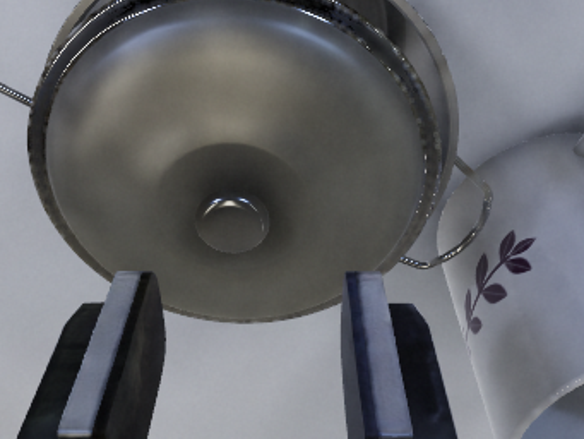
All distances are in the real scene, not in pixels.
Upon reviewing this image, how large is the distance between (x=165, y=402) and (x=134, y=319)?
0.224 meters

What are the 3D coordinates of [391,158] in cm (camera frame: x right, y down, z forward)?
(2.1, -1.3, 13.5)

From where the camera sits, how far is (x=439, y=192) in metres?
0.149

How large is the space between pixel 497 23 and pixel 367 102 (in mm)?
91

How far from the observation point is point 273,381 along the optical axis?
0.298m

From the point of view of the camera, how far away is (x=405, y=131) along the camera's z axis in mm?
133

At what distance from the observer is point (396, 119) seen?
0.430 feet

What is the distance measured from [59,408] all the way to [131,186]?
5.8 cm

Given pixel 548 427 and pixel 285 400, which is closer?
pixel 548 427

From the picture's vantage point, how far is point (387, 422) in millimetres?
83

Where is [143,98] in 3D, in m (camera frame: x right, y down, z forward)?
(-0.030, -0.024, 0.125)

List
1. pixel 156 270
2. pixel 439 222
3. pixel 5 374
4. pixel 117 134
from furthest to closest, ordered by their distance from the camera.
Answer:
pixel 5 374 → pixel 439 222 → pixel 156 270 → pixel 117 134

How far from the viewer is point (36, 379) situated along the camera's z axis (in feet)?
0.975

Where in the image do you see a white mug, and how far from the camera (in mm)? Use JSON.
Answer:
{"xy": [581, 381], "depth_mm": 148}

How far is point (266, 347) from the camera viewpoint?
0.931 ft

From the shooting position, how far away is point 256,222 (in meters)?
0.132

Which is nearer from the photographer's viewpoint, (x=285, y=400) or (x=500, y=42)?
(x=500, y=42)

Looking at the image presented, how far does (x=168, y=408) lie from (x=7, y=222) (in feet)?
0.415

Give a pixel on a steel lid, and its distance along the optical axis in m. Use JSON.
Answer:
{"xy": [136, 163], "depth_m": 0.133}
